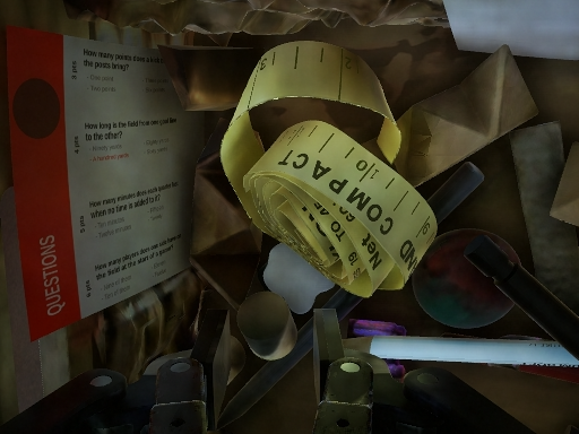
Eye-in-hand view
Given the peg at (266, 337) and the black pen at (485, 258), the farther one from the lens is the peg.
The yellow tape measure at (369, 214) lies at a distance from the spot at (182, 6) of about 7.5 centimetres.
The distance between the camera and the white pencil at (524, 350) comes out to 17.9 centimetres.
